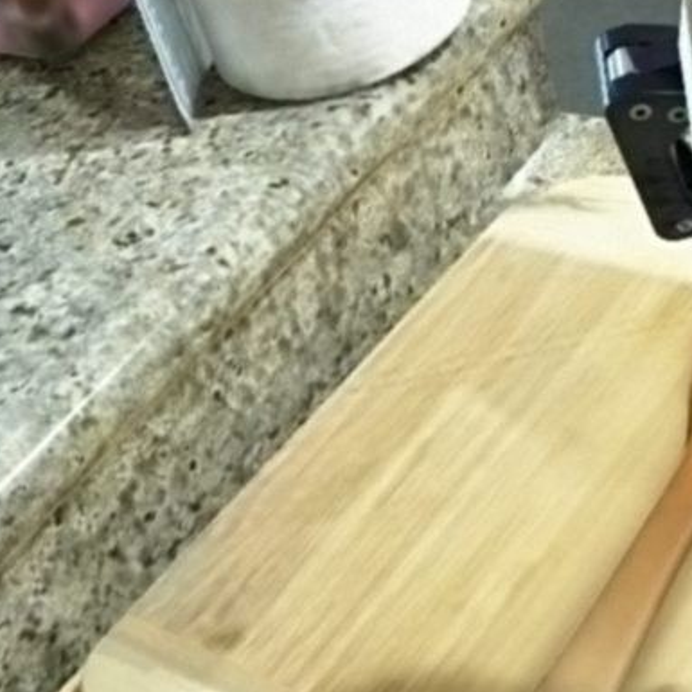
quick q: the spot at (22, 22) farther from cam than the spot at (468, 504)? Yes
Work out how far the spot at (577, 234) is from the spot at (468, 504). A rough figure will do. 18 cm
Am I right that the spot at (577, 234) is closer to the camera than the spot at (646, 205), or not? No
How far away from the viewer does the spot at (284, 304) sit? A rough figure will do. 81 cm
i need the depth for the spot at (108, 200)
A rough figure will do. 82 cm
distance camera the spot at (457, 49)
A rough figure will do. 86 cm
